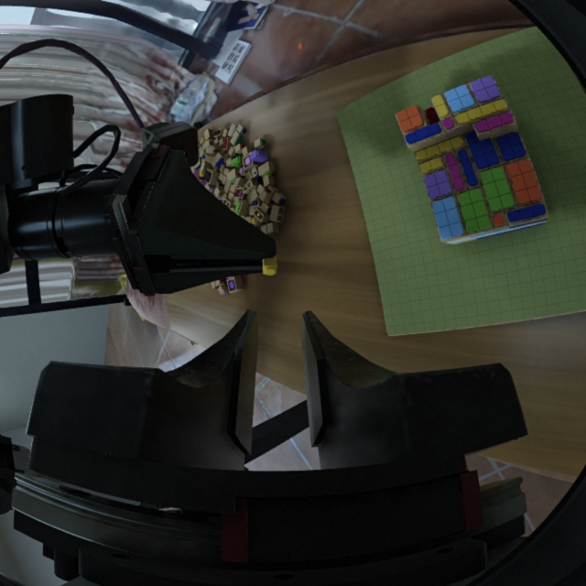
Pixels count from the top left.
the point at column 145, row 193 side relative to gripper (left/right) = left
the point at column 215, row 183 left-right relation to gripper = left
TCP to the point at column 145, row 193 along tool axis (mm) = 71
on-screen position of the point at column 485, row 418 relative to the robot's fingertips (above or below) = below
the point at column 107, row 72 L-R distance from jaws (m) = 0.152 to the left
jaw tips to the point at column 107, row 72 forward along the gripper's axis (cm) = 18.9
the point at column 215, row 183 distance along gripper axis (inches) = 9.5
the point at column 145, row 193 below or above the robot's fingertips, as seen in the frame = above
